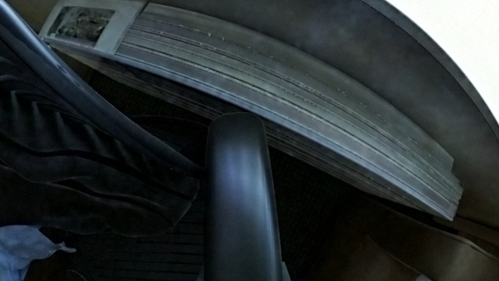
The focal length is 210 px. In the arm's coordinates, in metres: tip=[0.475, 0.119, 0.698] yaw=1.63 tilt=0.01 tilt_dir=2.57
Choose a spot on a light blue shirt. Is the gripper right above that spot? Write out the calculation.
Light blue shirt: at (26, 241)
Spot straight below the gripper: (243, 171)
Error right in the image ≈ -0.403 m
Error up in the image ≈ -0.066 m
Image right, in the arm's axes = (cos(yaw), sin(yaw)) = (cos(1.63), sin(1.63)) = (-0.059, 0.998)
Image up, in the arm's axes = (-sin(yaw), cos(yaw)) = (-0.998, -0.059)
Move = error right × image right + error up × image up = -0.403 × (-0.059, 0.998) + (-0.066) × (-0.998, -0.059) = (0.090, -0.398) m
New position = tip + move = (0.475, 0.119) + (0.090, -0.398) = (0.565, -0.279) m
Distance to move = √(0.090² + (-0.398)²) = 0.408 m
Lined up (within 0.02 m)? 0.408 ≥ 0.02, so no
